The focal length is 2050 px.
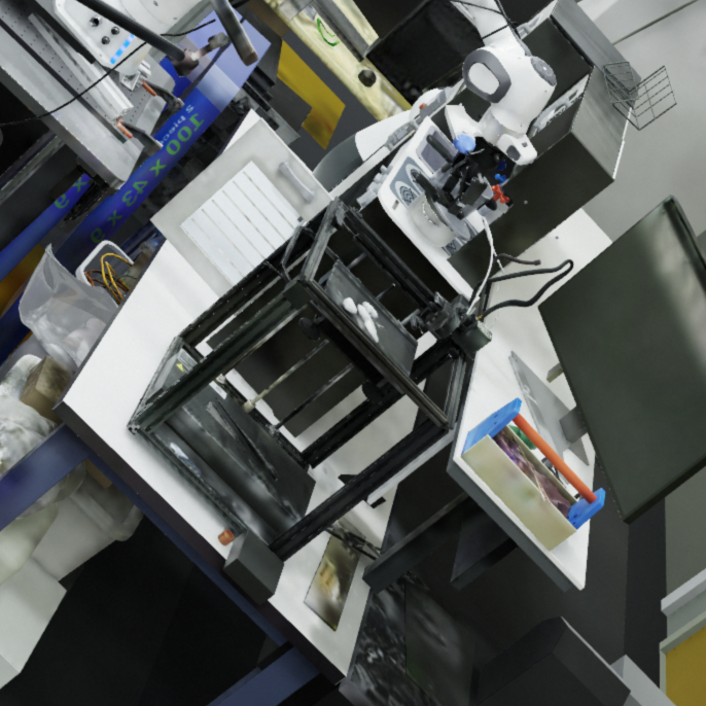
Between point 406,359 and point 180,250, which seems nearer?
point 406,359

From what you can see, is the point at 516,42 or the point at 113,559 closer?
the point at 516,42

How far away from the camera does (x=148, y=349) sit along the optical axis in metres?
4.131

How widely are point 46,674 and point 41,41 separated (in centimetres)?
150.2

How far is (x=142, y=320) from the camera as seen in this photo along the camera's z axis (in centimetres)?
418.9

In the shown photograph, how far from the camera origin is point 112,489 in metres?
4.411

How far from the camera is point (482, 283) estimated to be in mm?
3959

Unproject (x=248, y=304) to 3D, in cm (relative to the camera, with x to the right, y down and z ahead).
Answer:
(-21.9, -10.3, 431.5)

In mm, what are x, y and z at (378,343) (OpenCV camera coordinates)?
(47, -18, 3862)

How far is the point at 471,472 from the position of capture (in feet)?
12.168

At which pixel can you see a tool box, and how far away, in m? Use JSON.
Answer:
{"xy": [490, 449], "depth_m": 3.690}

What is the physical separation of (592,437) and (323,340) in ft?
2.000

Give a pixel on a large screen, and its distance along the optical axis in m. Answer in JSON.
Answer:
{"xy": [646, 394], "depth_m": 4.018}

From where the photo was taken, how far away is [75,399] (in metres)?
3.790

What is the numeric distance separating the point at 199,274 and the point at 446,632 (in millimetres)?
917

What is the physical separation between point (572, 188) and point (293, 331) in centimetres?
66.6

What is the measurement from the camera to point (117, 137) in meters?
4.131

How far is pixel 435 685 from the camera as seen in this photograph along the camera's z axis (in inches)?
163.80

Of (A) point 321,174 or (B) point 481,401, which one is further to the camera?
(A) point 321,174
